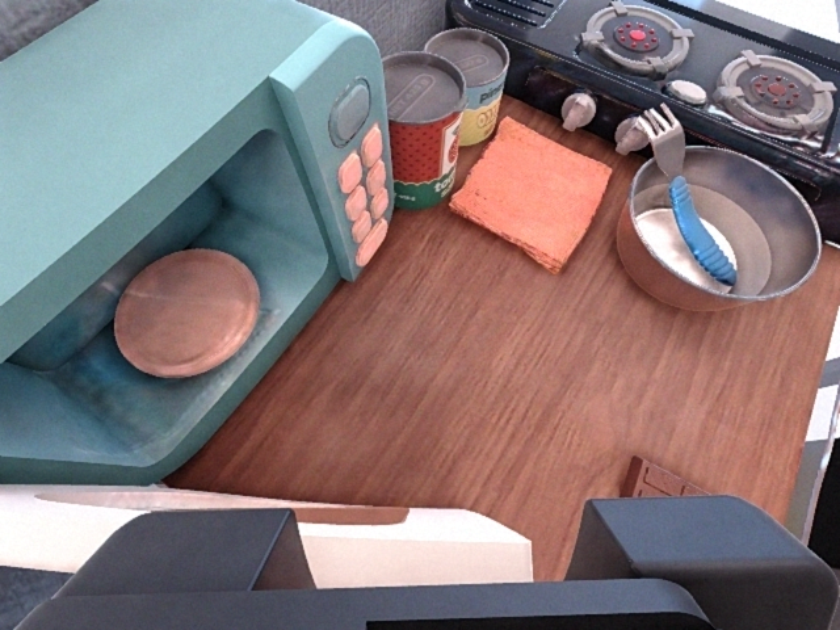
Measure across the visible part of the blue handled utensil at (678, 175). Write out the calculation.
Real size ≈ 12.8 cm
Endpoints: (654, 110), (720, 283)
Apparent size = √((720 − 654)² + (283 − 110)²) = 185 px
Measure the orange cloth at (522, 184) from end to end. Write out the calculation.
Real size ≈ 10.1 cm
Endpoints: (480, 158), (589, 225)
Apparent size = √((589 − 480)² + (225 − 158)²) = 128 px
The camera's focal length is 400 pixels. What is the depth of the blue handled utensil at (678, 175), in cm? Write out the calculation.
Distance = focal length × real size / apparent size = 400 × 12.8 / 185 = 27.7 cm
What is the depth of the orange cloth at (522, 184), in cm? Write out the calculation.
Distance = focal length × real size / apparent size = 400 × 10.1 / 128 = 31.6 cm
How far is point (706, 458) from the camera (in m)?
0.240
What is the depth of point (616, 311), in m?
0.277
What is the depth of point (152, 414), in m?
0.220
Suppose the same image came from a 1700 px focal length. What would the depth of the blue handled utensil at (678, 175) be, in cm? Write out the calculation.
Distance = focal length × real size / apparent size = 1700 × 12.8 / 185 = 117.6 cm
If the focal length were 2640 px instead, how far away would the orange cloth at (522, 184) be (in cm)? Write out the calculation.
Distance = focal length × real size / apparent size = 2640 × 10.1 / 128 = 208.3 cm
